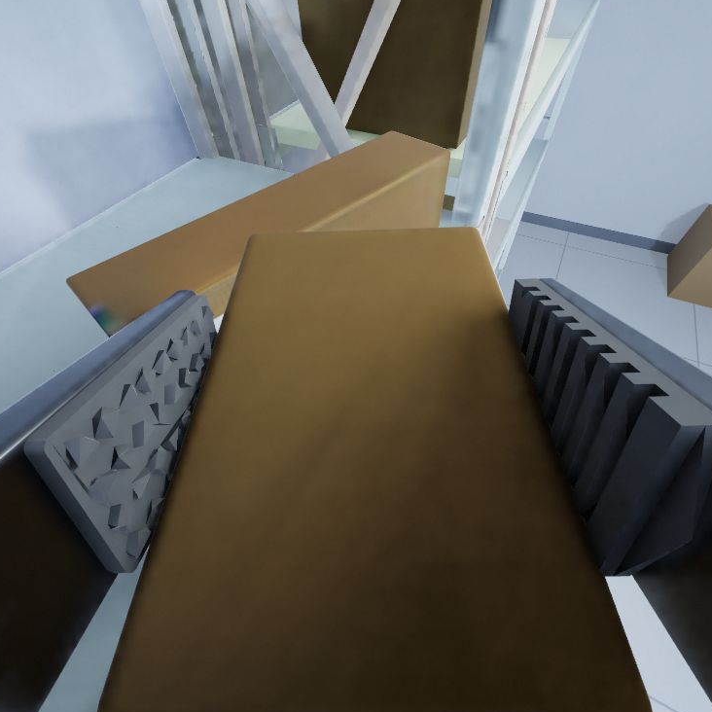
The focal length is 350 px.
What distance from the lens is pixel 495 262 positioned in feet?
3.438

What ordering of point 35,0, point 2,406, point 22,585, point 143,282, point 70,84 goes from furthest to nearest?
point 70,84 > point 35,0 > point 2,406 > point 143,282 > point 22,585

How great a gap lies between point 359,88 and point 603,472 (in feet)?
1.701

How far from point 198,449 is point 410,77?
1.794 feet

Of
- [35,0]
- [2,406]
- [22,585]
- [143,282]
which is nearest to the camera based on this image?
[22,585]

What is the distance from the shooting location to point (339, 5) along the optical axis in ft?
1.389

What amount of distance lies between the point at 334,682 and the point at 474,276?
0.219 ft

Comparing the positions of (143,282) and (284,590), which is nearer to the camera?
(284,590)

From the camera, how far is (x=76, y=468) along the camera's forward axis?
36mm

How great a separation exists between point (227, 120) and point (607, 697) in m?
0.603

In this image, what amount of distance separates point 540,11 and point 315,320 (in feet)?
1.117

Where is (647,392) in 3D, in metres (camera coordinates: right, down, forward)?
(0.029, 0.004, 0.035)

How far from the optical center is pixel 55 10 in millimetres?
329

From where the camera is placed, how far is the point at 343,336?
0.209 ft

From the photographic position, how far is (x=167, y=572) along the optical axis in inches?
1.68

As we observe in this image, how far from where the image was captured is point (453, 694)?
3.5 centimetres

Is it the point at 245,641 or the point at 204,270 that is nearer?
the point at 245,641

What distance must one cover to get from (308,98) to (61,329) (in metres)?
0.321

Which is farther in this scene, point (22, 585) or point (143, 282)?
point (143, 282)

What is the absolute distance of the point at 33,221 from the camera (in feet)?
1.221

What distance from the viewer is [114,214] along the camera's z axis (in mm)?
405

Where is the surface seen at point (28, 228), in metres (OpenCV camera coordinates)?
(-0.346, -0.136, 0.371)

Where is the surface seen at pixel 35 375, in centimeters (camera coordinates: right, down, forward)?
(-24.5, 1.5, 26.9)
